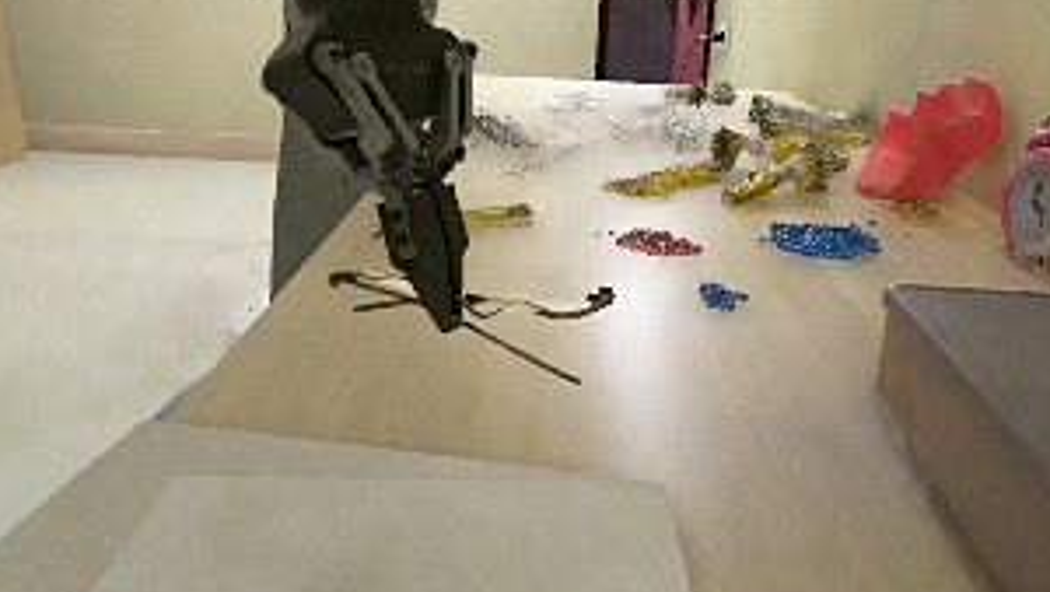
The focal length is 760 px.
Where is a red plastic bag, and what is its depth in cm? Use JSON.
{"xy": [904, 166], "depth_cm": 76.9}
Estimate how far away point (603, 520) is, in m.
0.290
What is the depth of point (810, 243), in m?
0.601
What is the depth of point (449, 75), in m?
0.318
